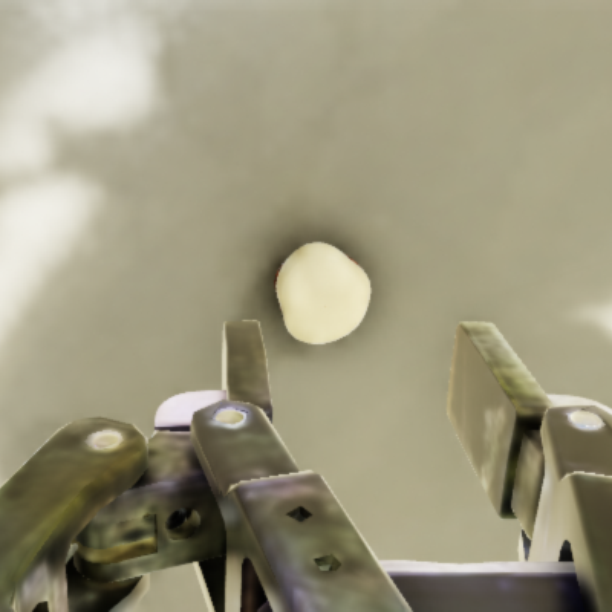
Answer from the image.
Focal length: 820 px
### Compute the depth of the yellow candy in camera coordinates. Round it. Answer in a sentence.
I'd estimate 0.20 metres.

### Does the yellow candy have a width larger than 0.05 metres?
no

